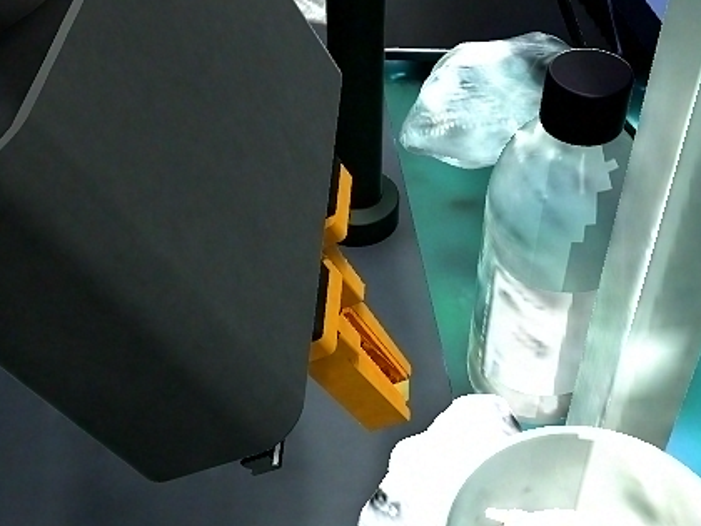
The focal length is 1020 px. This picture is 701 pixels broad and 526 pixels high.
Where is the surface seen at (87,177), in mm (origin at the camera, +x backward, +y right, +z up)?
(-172, -45, 15)

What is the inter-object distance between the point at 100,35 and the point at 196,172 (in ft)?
0.108

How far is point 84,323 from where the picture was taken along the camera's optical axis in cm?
18.5

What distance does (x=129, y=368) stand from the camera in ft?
0.637

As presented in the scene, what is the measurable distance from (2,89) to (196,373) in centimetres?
6.3

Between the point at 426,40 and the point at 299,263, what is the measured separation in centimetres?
47.2

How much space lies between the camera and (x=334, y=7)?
0.462 m

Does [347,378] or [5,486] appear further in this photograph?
[5,486]

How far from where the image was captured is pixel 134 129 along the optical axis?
0.624ft

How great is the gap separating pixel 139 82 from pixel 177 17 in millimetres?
29

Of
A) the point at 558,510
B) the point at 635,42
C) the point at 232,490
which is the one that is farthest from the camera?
the point at 635,42

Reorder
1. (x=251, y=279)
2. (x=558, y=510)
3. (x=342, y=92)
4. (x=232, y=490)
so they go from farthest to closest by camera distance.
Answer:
(x=342, y=92) → (x=232, y=490) → (x=558, y=510) → (x=251, y=279)

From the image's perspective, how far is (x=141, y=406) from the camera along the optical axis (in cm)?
20.3

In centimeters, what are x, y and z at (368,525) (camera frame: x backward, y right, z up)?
(-42.6, 0.7, -10.9)

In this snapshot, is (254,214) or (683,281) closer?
(254,214)

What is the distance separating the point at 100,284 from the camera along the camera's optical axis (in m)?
0.178

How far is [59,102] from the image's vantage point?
172 mm

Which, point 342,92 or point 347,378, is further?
point 342,92

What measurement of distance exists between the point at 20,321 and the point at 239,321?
0.042m

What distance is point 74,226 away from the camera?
0.561ft

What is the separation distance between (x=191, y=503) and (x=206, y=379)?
10.19 inches

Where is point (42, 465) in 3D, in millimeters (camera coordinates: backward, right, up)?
(-453, -138, -90)

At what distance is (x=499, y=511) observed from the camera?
0.381 m
